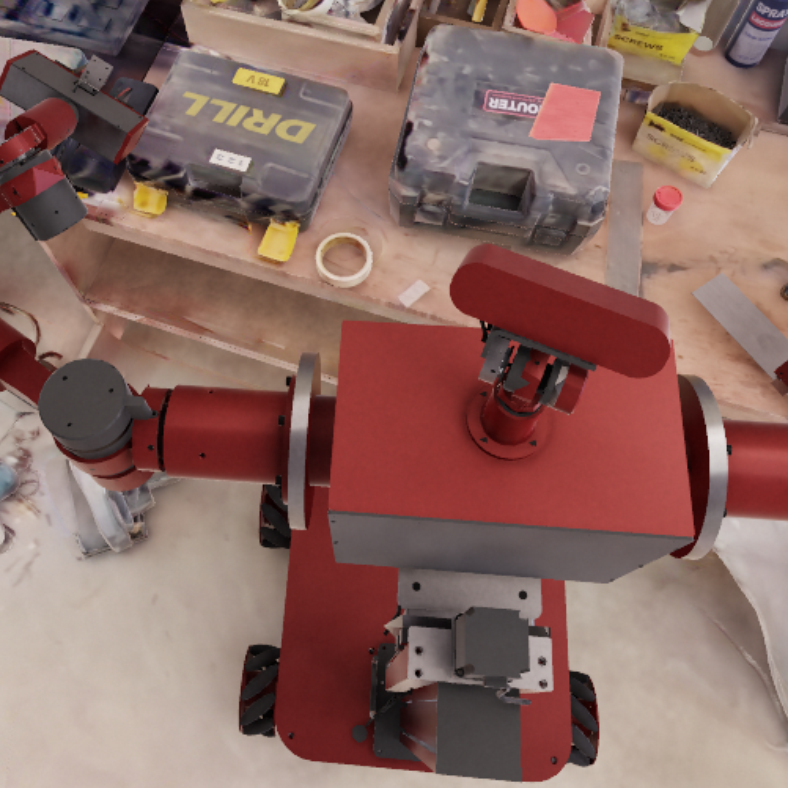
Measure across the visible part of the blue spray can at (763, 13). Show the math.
Real span ≈ 6.4 cm
Endpoints: (748, 4), (781, 25)
Span in the image = sqrt((781 - 748)^2 + (25 - 4)^2) = 39 px
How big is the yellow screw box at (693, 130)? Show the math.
Real span ≈ 16.1 cm
Endpoints: (646, 107), (737, 152)
Span in the image = sqrt((737 - 646)^2 + (152 - 107)^2) = 102 px
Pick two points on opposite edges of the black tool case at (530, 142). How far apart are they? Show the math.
Real span ≈ 31.9 cm
Endpoints: (402, 121), (611, 156)
Span in the image = sqrt((611 - 402)^2 + (156 - 121)^2) = 212 px
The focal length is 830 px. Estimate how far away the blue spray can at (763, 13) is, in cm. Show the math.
Depth = focal length * real span / span in the image = 830 * 6.4 / 39 = 136.2 cm
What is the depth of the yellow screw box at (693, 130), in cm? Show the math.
Depth = focal length * real span / span in the image = 830 * 16.1 / 102 = 131.0 cm
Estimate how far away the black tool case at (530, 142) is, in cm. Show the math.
Depth = focal length * real span / span in the image = 830 * 31.9 / 212 = 124.9 cm
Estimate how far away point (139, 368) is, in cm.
221.4
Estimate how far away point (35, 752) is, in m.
1.829
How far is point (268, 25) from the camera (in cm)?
149.1
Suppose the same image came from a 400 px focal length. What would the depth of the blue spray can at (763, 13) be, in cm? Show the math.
Depth = focal length * real span / span in the image = 400 * 6.4 / 39 = 65.6 cm
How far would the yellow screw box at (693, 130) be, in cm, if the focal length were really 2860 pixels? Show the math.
Depth = focal length * real span / span in the image = 2860 * 16.1 / 102 = 451.4 cm
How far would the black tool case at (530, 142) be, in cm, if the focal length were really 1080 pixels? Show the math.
Depth = focal length * real span / span in the image = 1080 * 31.9 / 212 = 162.5 cm
